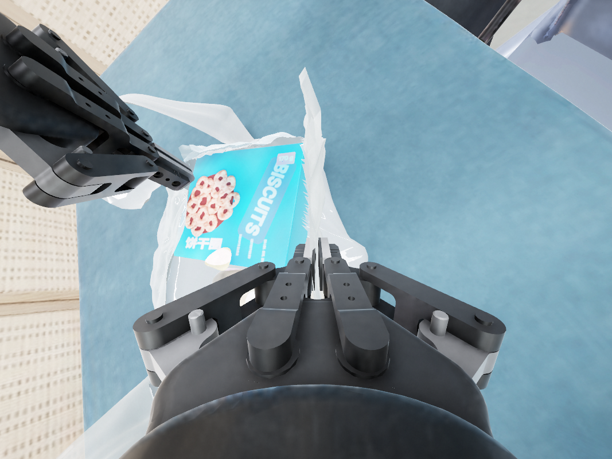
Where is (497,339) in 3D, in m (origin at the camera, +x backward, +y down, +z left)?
(-0.065, 0.035, -0.061)

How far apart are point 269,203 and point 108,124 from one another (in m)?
0.12

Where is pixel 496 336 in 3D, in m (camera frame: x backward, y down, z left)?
(-0.065, 0.033, -0.060)

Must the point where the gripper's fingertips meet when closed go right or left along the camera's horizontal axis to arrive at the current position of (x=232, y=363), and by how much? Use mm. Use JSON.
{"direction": "left", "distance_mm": 29}

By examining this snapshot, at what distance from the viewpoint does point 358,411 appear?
24 mm

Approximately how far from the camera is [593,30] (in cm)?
25.0

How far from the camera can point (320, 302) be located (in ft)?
0.28

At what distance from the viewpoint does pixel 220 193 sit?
0.817ft

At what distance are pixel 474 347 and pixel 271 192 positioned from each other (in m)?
0.19

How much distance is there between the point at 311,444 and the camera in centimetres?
2.1

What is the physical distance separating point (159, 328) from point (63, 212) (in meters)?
1.06

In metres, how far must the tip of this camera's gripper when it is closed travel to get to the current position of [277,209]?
0.08

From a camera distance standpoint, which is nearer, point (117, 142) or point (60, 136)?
point (60, 136)

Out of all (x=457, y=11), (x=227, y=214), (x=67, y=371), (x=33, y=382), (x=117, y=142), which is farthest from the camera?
(x=67, y=371)

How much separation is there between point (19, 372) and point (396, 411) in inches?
34.70

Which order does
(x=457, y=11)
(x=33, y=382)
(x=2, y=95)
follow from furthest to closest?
(x=33, y=382) → (x=457, y=11) → (x=2, y=95)

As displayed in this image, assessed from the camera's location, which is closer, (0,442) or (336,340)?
(336,340)

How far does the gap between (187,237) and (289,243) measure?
13.4 cm

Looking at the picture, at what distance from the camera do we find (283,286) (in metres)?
0.09

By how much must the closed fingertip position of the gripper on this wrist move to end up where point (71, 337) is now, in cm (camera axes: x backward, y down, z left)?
(-46.7, 27.8, 65.0)

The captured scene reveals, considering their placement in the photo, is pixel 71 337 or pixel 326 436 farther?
pixel 71 337

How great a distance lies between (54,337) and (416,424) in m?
0.92

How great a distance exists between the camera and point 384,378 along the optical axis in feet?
0.18

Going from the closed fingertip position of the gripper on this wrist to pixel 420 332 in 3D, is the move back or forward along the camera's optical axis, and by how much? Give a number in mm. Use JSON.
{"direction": "back", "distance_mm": 77}

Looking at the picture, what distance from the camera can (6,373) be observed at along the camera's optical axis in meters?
0.51

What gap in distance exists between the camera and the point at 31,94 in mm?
98

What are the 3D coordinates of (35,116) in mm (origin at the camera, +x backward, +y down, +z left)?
(-93, -47, 111)
